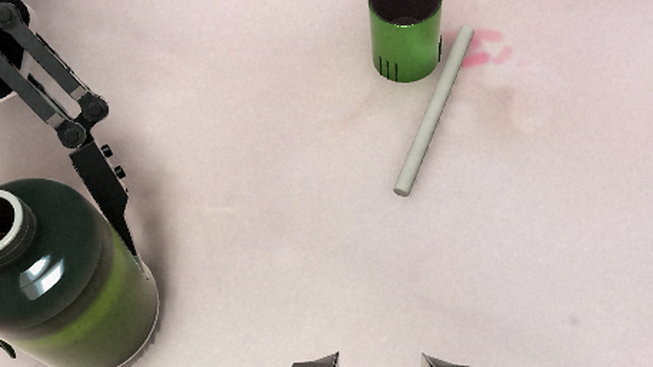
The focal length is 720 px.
In terms of depth, which comes first from the camera: point 43,233 or the pale grey-green stick at pixel 427,130? point 43,233
In terms of depth, which comes first from the camera: point 105,163 or the green cylindrical container at pixel 410,10? point 105,163
In terms of depth, which comes first from the camera: point 433,127 or point 73,80? point 73,80
Quick check: how far is the green cylindrical container at pixel 410,10 from the pale grey-green stick at pixel 427,130? I need it in mm. 66 millimeters
Quick sanity check: point 30,200 more than 650 millimeters out from the camera? no
Depth reading at point 86,254? I need it in mm. 256 millimeters
How far would I have to move to get from point 9,4 to point 433,127 in a straight line? I need it in mm. 196 millimeters
What's the distance from my viewpoint to point 9,4? I need it in mm. 256 millimeters
